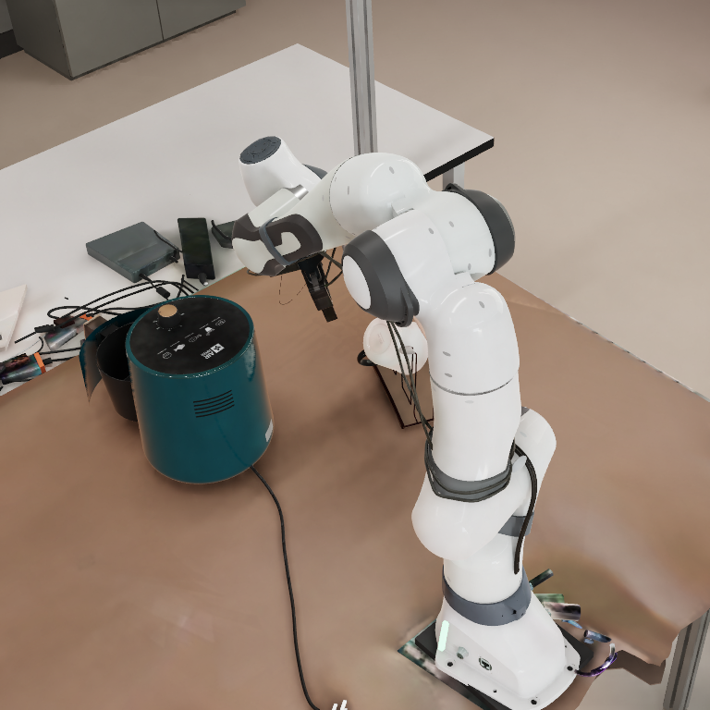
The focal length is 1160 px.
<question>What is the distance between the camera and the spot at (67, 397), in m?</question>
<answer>The spot at (67, 397) sits 2.22 m from the camera.</answer>
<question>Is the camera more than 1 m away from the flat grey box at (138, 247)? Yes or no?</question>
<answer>Yes</answer>
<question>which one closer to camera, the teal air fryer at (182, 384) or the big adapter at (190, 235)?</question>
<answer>In this photo, of the teal air fryer at (182, 384) and the big adapter at (190, 235), the one closer to the camera is the teal air fryer.</answer>
